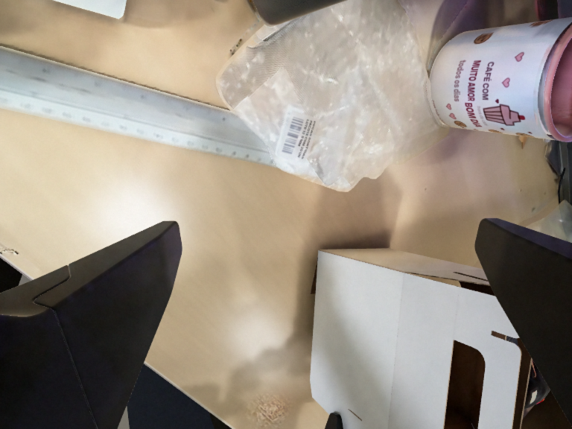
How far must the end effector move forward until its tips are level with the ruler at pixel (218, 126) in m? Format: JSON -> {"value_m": 0.160}
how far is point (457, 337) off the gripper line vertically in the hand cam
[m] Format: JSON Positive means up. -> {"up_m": -0.094}
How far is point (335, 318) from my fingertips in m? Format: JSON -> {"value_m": 0.208}
